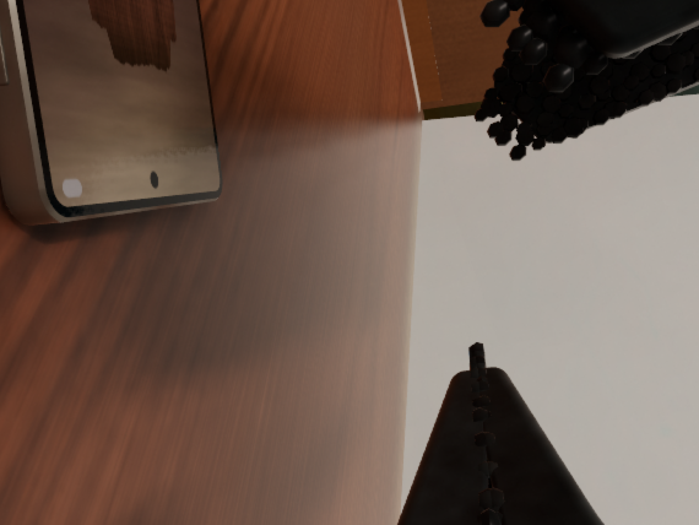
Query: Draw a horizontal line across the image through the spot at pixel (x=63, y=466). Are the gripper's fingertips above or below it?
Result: Above.
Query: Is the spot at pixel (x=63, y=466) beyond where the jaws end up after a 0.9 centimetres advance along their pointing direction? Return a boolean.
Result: True
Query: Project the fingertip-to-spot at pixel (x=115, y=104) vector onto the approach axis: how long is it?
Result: About 6.9 centimetres.
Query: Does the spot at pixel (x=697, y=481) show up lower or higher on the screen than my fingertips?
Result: Lower.
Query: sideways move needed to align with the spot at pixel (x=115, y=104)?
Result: Left 6.7 centimetres.
